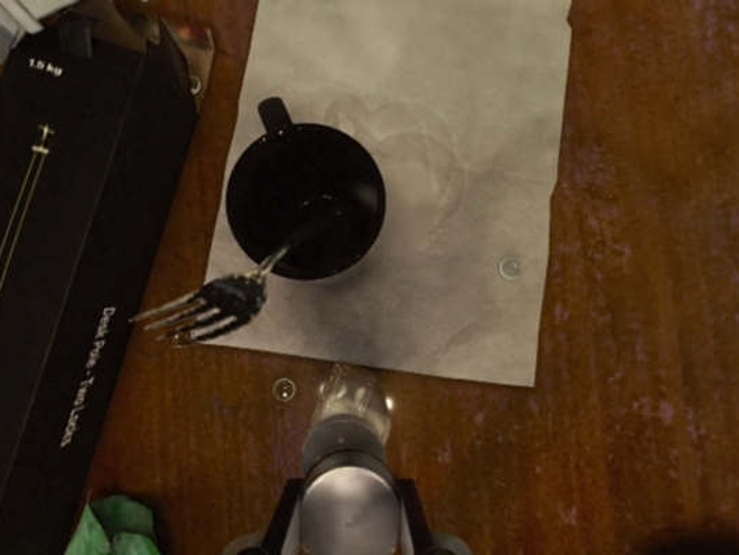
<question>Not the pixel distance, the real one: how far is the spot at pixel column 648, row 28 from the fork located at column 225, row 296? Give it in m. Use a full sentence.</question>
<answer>Taking depth into account, the spot at pixel column 648, row 28 and the fork located at column 225, row 296 are 0.413 m apart.</answer>
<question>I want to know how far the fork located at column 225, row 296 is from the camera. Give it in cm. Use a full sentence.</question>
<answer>The distance between the lens and the fork located at column 225, row 296 is 12.3 cm.</answer>
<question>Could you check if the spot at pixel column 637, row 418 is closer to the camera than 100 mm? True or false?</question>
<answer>false</answer>
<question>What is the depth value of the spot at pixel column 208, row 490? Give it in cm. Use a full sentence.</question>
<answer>The range from the camera to the spot at pixel column 208, row 490 is 23.0 cm.</answer>
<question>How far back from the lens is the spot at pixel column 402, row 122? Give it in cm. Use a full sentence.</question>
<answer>The spot at pixel column 402, row 122 is at a depth of 25.2 cm.</answer>
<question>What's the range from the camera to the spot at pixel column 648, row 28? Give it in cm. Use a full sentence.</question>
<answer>In this image, the depth of the spot at pixel column 648, row 28 is roughly 26.9 cm.</answer>
